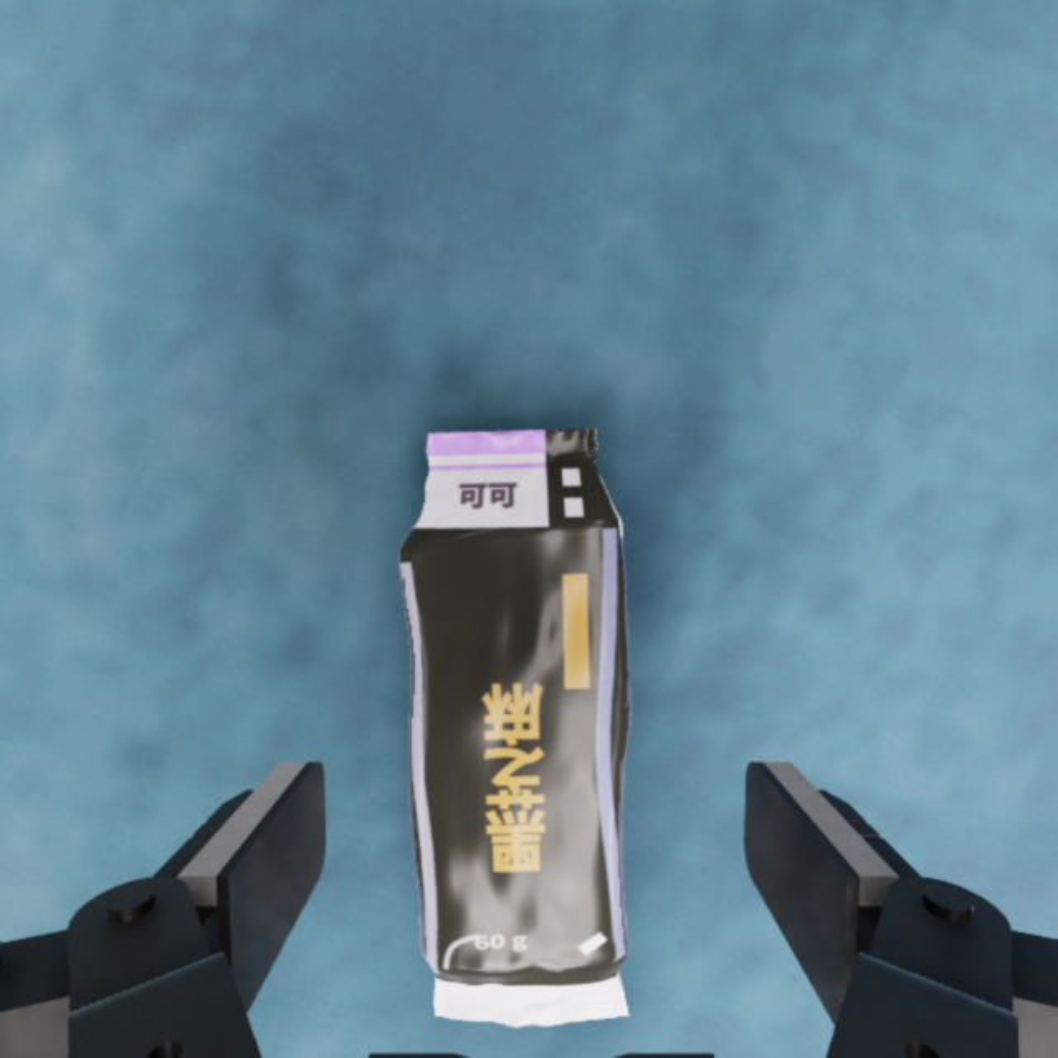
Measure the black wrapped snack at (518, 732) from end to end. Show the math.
Physical span ≈ 14.4 cm
Edges: (506, 431), (531, 1026)
Span in pixels = √((531 − 506)² + (1026 − 431)²) = 596 px
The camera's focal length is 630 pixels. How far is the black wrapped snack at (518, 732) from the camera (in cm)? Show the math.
Distance = focal length × physical span ÷ span in pixels = 630 × 14.4 ÷ 596 = 15.2 cm
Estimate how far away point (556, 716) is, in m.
0.144
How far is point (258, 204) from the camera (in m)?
0.174
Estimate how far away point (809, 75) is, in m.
0.172
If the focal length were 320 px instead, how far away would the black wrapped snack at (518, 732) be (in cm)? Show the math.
Distance = focal length × physical span ÷ span in pixels = 320 × 14.4 ÷ 596 = 7.7 cm
